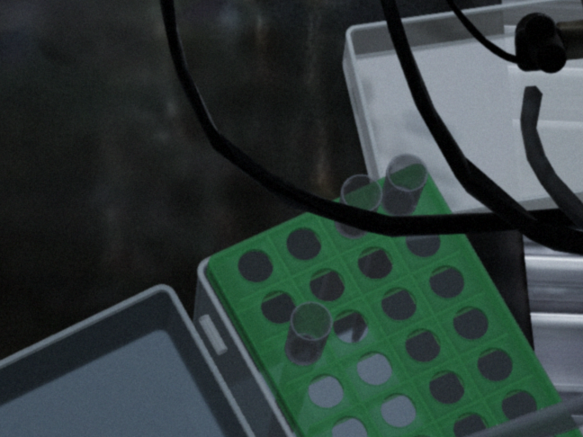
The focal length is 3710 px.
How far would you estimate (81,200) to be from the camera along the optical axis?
1.388m

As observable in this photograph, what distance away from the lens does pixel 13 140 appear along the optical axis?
139.5cm

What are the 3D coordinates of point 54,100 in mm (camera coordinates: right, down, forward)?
(-90, -45, 1403)

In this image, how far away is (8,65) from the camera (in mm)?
1407

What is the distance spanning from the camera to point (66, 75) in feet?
4.620

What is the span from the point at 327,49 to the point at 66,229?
127 mm

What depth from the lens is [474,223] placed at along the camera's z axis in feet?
2.975

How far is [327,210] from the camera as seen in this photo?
0.910 m

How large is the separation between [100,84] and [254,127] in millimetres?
61

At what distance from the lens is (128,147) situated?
1.398 metres

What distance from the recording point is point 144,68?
1.412 m

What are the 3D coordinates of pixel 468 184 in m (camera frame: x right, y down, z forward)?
(0.042, -0.008, 0.879)

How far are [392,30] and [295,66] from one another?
0.500 metres

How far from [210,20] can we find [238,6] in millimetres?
12

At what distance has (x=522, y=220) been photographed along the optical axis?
0.857m

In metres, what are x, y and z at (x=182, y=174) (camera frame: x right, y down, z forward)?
(-0.041, -0.016, 1.396)

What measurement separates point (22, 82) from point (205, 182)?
80 mm

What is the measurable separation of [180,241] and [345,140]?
7.7 centimetres
